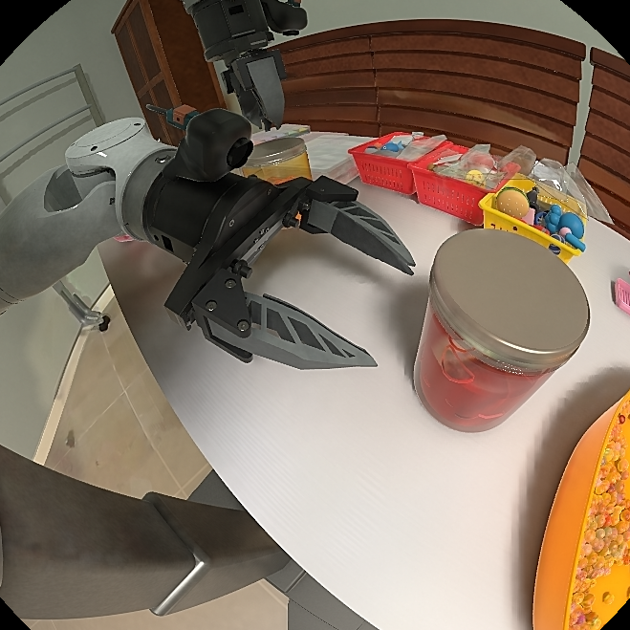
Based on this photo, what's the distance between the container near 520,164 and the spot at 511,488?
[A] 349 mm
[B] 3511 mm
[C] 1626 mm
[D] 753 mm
[A] 349 mm
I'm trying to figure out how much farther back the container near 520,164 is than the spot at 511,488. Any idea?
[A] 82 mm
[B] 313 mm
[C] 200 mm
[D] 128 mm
[D] 128 mm
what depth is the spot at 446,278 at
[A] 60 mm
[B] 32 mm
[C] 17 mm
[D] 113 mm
[D] 113 mm
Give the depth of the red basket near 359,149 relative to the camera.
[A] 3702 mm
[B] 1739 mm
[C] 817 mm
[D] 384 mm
[D] 384 mm
